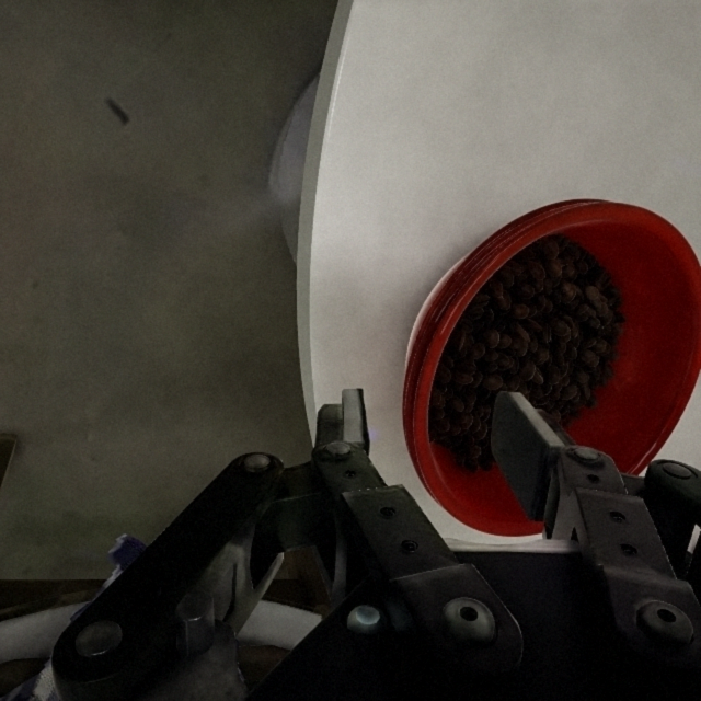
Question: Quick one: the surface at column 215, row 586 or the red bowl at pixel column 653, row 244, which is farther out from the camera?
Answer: The red bowl at pixel column 653, row 244

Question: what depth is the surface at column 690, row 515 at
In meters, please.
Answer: 0.110 m

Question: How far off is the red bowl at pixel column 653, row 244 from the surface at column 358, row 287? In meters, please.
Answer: 0.138 m

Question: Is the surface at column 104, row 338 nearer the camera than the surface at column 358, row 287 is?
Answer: No

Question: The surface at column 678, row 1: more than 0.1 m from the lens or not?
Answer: Yes

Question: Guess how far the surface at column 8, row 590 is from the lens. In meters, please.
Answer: 0.699 m

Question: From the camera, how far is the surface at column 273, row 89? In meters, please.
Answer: 0.910 m

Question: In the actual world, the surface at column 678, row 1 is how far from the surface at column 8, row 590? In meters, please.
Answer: 0.901 m

